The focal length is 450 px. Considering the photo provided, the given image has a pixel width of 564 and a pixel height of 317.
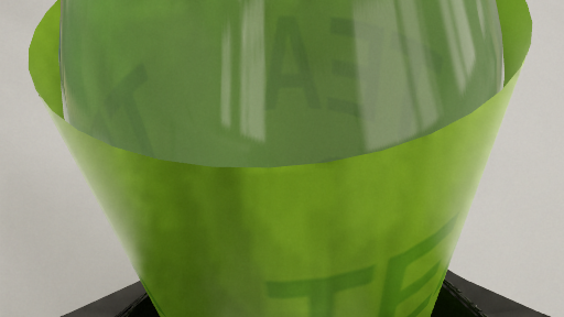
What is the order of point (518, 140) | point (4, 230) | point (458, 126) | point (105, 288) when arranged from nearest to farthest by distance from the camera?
point (458, 126) → point (105, 288) → point (4, 230) → point (518, 140)

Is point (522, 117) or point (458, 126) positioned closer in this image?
point (458, 126)

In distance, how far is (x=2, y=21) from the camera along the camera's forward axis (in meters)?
0.435

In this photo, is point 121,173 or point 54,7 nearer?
point 121,173

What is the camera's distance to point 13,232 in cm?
26.6

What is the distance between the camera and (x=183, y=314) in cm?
6.8

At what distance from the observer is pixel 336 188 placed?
0.137ft

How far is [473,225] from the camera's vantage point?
30.7cm

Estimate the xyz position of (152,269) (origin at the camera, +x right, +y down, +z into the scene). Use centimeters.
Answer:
(-1.8, 1.5, 6.1)

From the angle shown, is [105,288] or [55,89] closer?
[55,89]

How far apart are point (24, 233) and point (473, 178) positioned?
277 millimetres

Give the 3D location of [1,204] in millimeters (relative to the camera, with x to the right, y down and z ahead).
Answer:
(-174, 28, 280)

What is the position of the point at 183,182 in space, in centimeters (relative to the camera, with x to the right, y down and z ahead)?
(-0.9, 0.2, 4.2)

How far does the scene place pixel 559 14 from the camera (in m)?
0.587

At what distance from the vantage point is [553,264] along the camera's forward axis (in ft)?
0.949

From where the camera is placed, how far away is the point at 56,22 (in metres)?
0.066

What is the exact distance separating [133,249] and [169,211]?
0.018m

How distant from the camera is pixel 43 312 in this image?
233 millimetres

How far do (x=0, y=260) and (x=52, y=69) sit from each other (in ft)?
0.777

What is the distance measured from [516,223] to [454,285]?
9.69 inches

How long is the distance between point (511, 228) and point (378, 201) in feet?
1.001

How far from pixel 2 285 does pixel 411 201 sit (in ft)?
0.858

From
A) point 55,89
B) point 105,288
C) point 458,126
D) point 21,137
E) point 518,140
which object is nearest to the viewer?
point 458,126
